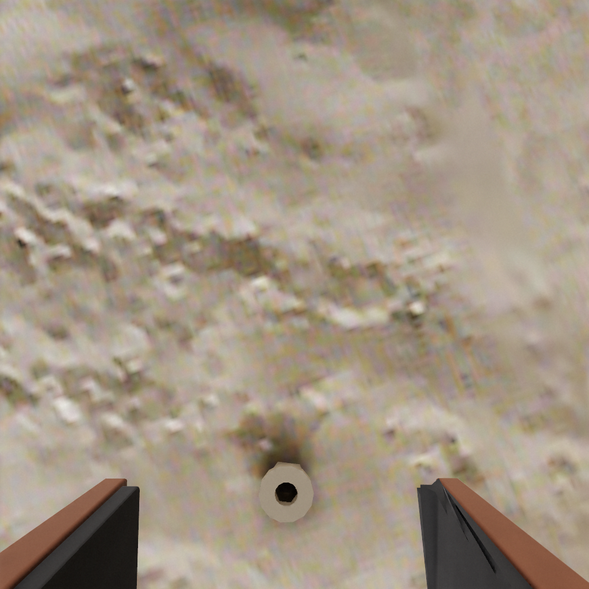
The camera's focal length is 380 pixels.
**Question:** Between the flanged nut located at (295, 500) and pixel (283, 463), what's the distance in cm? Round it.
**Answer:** It's about 1 centimeter.

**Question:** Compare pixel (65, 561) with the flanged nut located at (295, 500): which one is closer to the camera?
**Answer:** Pixel (65, 561), I think.

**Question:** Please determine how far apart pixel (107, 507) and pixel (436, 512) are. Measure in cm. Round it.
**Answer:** About 6 centimeters, straight-line.

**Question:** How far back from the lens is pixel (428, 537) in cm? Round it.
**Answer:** 7 centimeters, roughly.

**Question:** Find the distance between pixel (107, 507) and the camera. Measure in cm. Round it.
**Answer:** It's roughly 6 centimeters from the lens.

